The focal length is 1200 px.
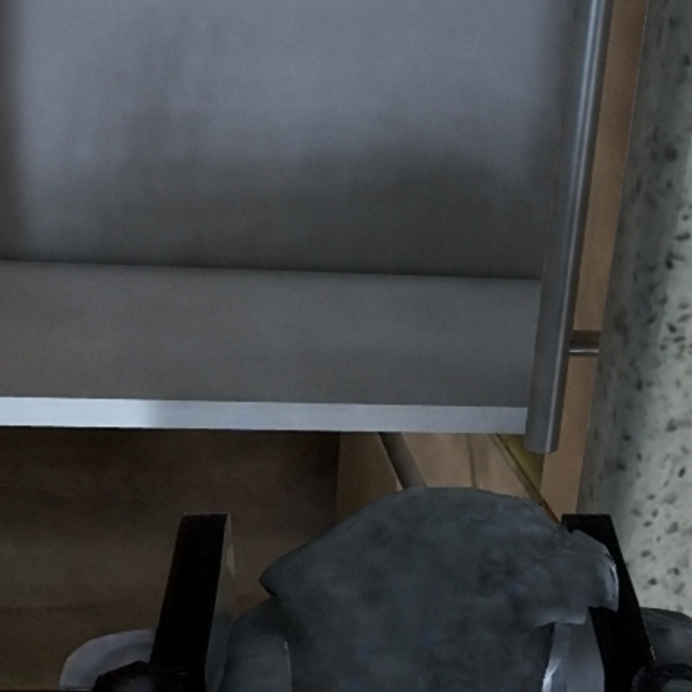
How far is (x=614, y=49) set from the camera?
1.414 ft

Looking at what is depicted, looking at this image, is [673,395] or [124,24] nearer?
[673,395]

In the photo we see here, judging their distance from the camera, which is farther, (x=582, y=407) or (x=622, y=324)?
(x=582, y=407)

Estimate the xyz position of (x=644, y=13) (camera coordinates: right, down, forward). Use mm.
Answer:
(99, -110, 404)

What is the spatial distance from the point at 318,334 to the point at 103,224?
0.181 meters

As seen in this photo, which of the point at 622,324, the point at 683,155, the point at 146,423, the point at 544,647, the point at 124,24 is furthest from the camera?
the point at 124,24

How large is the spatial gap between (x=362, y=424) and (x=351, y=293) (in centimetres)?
19.3

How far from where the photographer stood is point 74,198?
70.3 centimetres

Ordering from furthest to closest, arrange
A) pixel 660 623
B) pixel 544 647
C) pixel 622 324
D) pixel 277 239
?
1. pixel 277 239
2. pixel 622 324
3. pixel 660 623
4. pixel 544 647

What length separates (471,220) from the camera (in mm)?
736

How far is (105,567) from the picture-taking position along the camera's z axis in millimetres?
1248

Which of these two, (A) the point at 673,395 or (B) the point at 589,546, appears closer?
(B) the point at 589,546

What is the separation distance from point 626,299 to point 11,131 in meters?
0.464

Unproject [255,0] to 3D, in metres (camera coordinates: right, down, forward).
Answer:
(-0.051, -0.194, 0.684)

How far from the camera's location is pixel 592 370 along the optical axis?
44.1 cm

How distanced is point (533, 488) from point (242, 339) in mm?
160

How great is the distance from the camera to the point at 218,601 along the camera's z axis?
16.2cm

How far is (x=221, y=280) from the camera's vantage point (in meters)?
0.696

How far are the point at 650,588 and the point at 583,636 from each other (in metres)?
0.186

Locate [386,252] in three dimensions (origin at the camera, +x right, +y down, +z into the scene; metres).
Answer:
(0.025, -0.057, 0.735)

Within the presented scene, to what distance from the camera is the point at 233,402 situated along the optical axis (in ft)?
1.621

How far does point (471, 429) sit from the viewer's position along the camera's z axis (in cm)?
51.1

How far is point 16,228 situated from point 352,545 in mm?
574
